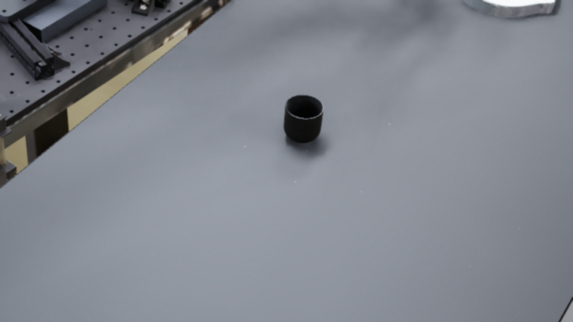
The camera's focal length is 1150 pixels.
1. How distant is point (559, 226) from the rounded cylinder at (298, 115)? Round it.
about 38 centimeters
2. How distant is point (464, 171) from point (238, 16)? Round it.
about 47 centimeters
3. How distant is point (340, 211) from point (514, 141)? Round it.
about 30 centimeters
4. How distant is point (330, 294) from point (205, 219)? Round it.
about 19 centimeters
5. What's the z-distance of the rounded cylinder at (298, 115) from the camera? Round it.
about 159 centimeters
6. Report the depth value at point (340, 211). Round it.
about 148 centimeters
